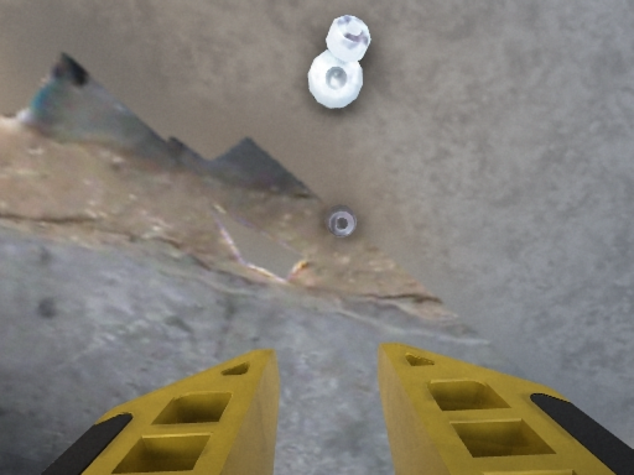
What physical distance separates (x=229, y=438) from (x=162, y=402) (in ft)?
0.061

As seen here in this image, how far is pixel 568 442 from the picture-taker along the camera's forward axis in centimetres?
5.0

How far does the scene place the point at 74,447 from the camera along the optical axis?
55 mm

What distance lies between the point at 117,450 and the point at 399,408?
49 millimetres

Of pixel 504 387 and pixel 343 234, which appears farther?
pixel 343 234

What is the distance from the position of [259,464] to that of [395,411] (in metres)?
0.029

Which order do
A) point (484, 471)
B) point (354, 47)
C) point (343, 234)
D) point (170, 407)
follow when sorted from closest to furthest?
1. point (484, 471)
2. point (170, 407)
3. point (354, 47)
4. point (343, 234)

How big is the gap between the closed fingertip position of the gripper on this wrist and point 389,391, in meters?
0.018

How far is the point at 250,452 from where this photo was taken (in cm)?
6.4

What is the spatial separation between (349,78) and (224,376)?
4.62 inches

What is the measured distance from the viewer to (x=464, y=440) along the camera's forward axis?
58 mm

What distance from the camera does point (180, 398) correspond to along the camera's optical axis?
69mm

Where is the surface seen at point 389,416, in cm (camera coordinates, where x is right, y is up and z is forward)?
(1.7, -4.1, 8.4)

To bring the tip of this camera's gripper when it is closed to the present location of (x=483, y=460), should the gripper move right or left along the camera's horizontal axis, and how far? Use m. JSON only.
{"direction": "right", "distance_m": 0.019}

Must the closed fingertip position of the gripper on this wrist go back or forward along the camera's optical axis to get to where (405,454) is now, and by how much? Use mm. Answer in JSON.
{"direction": "back", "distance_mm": 24}

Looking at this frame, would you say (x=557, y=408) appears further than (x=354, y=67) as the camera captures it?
No

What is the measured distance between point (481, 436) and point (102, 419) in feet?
0.204

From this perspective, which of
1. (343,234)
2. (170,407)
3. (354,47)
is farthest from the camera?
(343,234)

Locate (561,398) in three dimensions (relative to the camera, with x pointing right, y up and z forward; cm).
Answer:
(4.0, -2.7, 6.1)

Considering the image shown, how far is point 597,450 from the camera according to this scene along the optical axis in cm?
4.8

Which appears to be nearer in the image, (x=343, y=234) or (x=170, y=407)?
(x=170, y=407)

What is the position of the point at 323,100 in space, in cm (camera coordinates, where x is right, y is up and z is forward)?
(0.3, 5.4, 14.6)

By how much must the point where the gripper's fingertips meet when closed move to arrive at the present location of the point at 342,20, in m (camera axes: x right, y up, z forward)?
(0.007, 0.112, 0.042)

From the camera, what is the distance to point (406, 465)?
0.069 metres

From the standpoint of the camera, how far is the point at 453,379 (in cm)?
6.9

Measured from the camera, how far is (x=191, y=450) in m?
0.058
